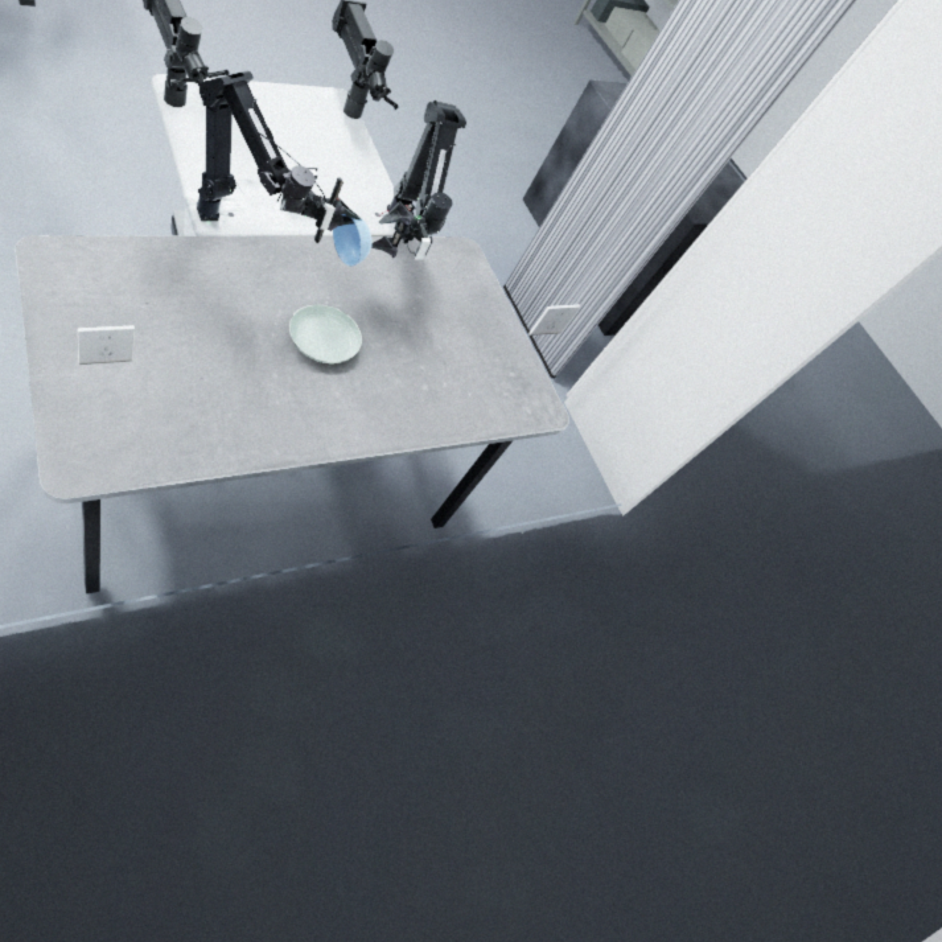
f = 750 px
(1) From this photo, how wide is the green plate at (328, 328)?
Solution: 0.19 metres
(2) what depth is the green plate at (328, 328) at
Solution: 2.04 metres
